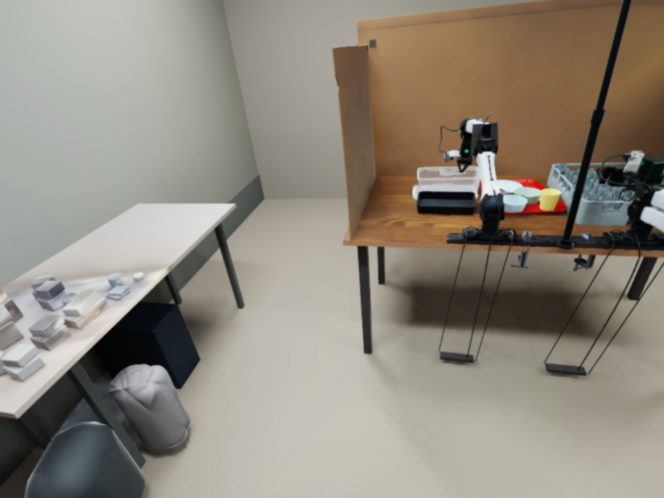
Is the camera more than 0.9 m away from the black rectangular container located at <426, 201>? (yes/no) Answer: Yes.
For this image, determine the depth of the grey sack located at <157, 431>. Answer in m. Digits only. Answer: 1.46
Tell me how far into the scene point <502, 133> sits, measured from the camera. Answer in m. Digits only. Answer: 1.93
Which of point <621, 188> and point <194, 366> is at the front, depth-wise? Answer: point <621, 188>
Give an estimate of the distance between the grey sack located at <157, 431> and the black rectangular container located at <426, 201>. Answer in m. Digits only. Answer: 1.61
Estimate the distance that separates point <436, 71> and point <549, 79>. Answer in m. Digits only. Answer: 0.55
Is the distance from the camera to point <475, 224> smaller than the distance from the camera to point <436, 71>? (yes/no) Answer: Yes.
